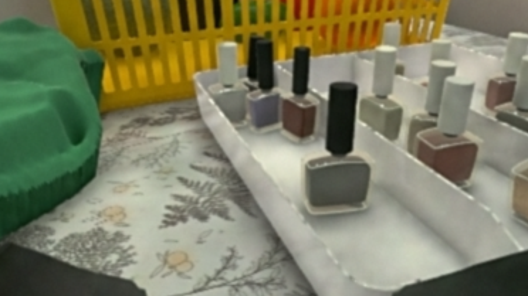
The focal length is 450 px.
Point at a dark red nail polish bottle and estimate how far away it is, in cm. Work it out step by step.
Pixel: (295, 116)
Opposite edges: (299, 94), (299, 142)
Size in the image = 142 − 94 = 48 px
Actual size ≈ 3.5 cm
Distance from the camera = focal length × actual size / size in the image = 450 × 3.5 / 48 = 32.8 cm
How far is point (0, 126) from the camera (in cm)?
23.3
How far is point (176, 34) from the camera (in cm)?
39.1
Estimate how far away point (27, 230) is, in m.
0.246
